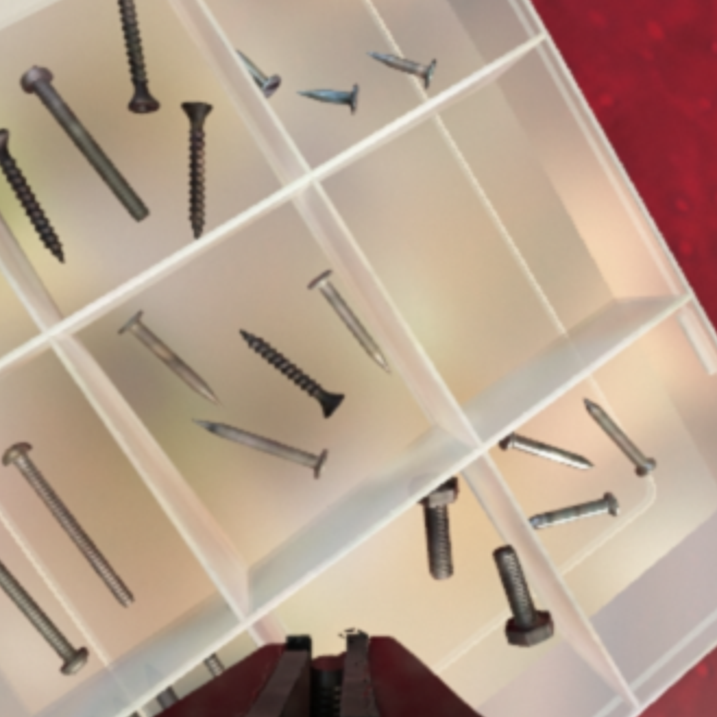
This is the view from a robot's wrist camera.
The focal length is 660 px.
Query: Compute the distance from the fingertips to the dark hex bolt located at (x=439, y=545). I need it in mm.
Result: The gap from the gripper tips to the dark hex bolt located at (x=439, y=545) is around 71 mm.
